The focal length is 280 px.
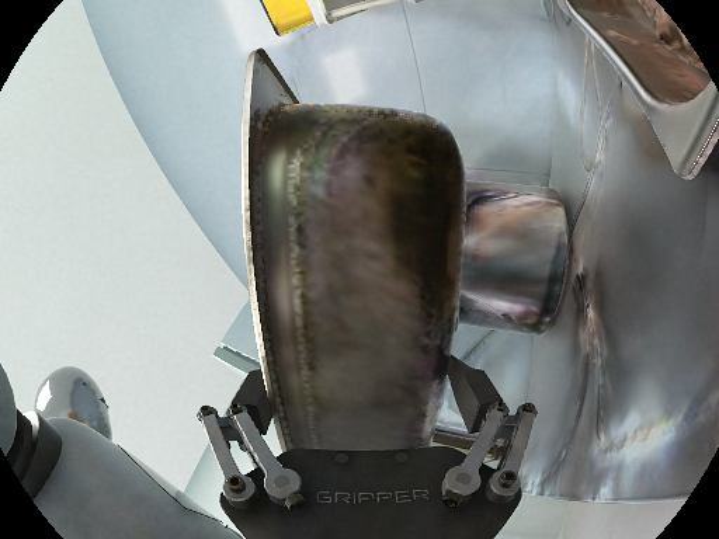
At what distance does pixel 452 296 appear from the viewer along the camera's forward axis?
4.92 inches

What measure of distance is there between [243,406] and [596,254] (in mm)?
482

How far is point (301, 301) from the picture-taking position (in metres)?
0.117

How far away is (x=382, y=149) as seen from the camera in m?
0.105

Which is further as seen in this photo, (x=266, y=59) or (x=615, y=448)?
(x=615, y=448)

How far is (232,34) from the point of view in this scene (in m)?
0.636

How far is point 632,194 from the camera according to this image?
20.2 centimetres

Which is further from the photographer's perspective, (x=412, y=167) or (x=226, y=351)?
(x=226, y=351)

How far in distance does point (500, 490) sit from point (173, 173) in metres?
1.922

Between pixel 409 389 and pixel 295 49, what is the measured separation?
3.054 ft

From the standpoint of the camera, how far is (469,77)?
1.838 ft

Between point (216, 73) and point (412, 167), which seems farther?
point (216, 73)

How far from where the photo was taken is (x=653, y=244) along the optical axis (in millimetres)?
162

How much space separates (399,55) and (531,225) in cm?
55.2

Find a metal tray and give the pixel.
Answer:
[365,205]

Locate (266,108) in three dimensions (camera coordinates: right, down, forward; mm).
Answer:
(-43, -74, 107)

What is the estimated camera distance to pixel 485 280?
52.9 centimetres

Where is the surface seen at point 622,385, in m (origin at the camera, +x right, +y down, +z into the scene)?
(0.283, 0.125, 0.181)
